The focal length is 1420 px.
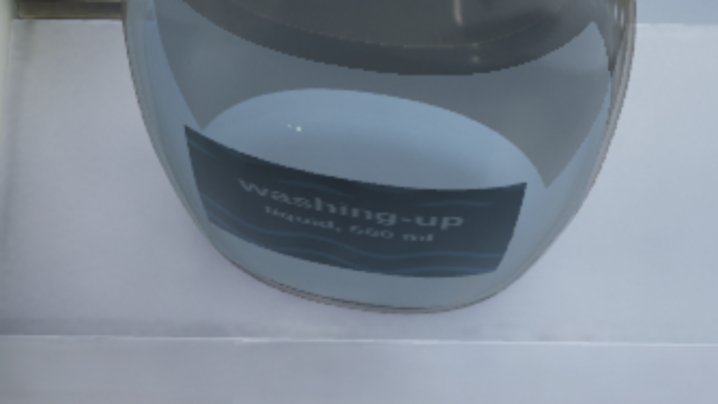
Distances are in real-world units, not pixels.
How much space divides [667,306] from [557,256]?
2.7cm

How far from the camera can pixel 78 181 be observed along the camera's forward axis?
338mm

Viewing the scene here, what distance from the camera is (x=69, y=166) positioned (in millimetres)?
339

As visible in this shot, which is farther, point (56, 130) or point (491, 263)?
point (56, 130)

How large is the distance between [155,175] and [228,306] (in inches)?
1.47

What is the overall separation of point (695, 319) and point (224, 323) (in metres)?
0.11

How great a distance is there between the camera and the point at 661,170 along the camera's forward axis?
0.34m

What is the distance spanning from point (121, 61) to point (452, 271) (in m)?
0.11

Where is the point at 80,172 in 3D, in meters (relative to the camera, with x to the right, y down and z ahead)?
(-0.067, -0.007, 0.339)

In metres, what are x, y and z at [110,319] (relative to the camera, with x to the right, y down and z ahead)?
(-0.057, 0.027, 0.326)

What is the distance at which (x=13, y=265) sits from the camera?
330 millimetres

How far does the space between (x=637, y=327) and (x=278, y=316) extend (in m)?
0.08

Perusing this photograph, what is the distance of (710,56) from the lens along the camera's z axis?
0.35 meters

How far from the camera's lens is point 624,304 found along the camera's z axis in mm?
329

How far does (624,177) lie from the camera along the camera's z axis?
340 mm

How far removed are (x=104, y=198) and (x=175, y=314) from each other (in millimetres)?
34

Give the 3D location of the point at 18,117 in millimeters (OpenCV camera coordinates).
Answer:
(-83, -21, 344)

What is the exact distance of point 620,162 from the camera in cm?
34.2

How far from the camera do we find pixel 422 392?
31.7cm

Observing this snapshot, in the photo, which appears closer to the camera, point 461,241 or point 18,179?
point 461,241
